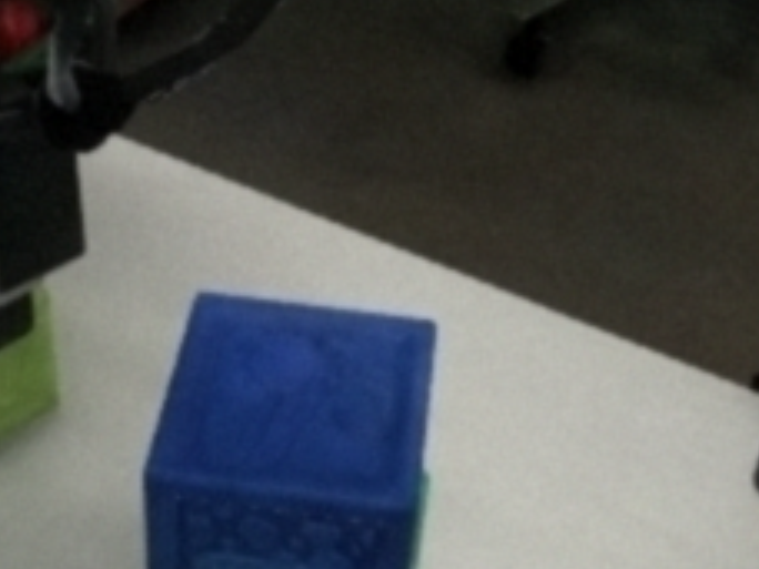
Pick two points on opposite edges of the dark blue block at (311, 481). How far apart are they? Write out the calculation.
Real size ≈ 5.3 cm
Opposite edges: (146, 460), (418, 496)
Size in pixels = √((418 - 146)² + (496 - 460)²) = 274 px
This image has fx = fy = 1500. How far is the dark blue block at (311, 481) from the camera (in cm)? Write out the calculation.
Depth = focal length · real size / size in pixels = 1500 · 5.3 / 274 = 29.0 cm
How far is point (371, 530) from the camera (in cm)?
29.2
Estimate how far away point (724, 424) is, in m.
0.518
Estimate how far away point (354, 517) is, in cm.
28.9
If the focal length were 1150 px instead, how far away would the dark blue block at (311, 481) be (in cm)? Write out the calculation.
Depth = focal length · real size / size in pixels = 1150 · 5.3 / 274 = 22.2 cm
